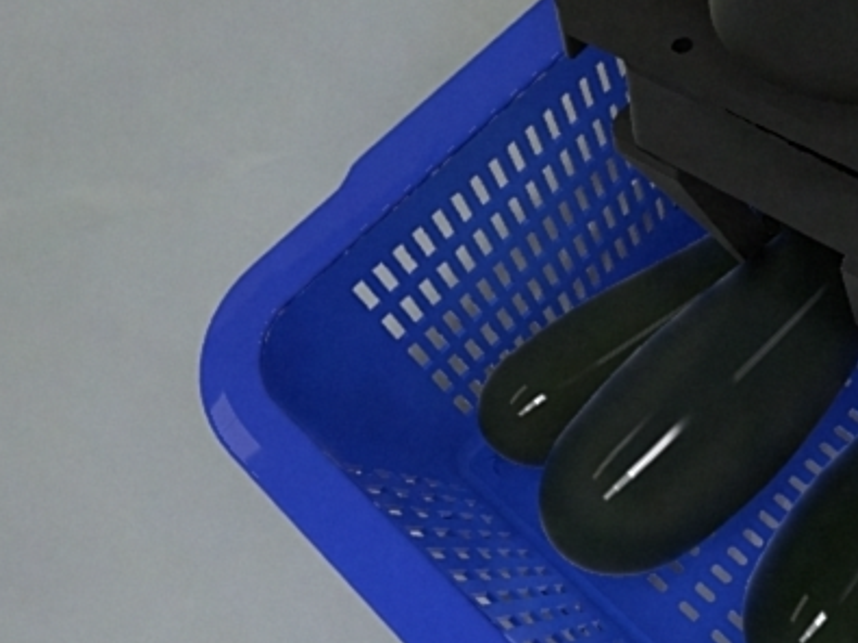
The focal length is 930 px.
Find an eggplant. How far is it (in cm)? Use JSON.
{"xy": [680, 487], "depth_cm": 20.7}
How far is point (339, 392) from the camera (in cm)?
26.1
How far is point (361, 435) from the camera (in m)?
0.263
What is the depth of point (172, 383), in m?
0.358
